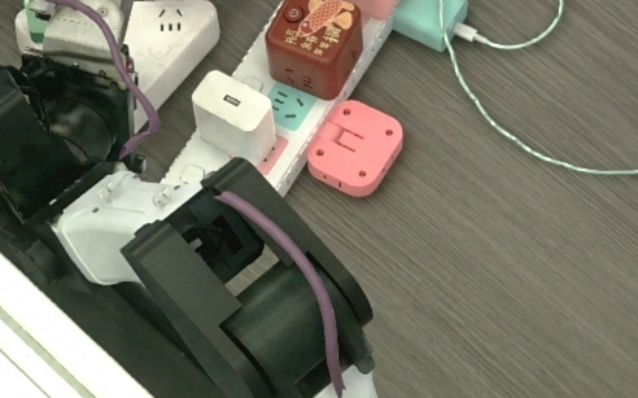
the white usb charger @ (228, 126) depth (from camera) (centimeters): 213
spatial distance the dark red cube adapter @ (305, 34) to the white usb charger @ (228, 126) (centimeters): 9
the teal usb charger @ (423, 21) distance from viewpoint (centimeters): 222
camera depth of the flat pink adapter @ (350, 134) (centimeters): 219
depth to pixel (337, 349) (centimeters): 171
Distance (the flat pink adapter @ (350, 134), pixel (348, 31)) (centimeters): 8
